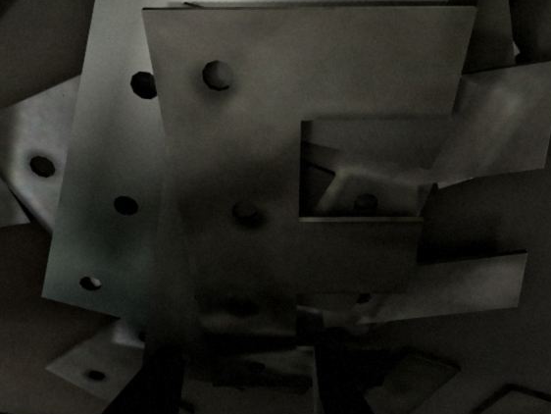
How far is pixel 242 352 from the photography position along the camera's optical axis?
11.9cm

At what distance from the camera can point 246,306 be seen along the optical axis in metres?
0.108

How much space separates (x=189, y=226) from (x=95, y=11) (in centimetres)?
4.1

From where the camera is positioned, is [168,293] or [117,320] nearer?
[168,293]

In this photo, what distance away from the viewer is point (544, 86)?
81 millimetres

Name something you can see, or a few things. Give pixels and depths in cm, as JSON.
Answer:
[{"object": "grey hinge leaf", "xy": [426, 56], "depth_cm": 7.0}]

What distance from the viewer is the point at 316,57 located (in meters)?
0.071

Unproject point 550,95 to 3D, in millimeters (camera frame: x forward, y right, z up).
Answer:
(82, 50, 20)

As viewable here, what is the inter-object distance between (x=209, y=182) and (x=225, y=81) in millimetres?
19

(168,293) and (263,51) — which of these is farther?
(168,293)

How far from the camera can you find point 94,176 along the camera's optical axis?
9.0 cm

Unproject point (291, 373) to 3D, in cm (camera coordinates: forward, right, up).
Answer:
(12.5, 0.5, -4.6)

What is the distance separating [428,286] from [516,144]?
39mm

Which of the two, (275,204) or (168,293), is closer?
(275,204)

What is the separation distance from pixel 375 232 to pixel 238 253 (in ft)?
0.095

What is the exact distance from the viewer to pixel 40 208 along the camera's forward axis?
0.328 feet

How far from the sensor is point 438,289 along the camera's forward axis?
11.0cm

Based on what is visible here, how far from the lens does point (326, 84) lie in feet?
0.240
